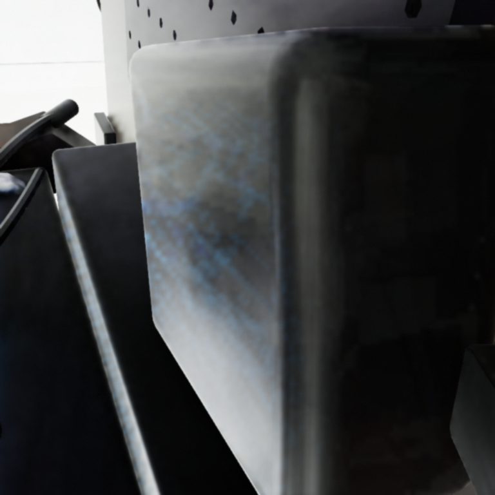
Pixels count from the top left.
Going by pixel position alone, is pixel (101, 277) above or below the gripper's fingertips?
above

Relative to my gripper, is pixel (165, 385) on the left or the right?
left

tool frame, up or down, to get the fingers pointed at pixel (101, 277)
down

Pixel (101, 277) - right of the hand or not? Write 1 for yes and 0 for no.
0

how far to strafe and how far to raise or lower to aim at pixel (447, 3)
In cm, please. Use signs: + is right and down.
4.6, -6.5

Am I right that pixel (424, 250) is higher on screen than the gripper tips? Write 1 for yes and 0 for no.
1

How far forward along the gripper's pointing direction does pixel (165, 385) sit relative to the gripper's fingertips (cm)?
6.2

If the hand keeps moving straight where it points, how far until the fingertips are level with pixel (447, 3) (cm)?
3.1

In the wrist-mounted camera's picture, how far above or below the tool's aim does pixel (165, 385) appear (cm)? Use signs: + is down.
6.0

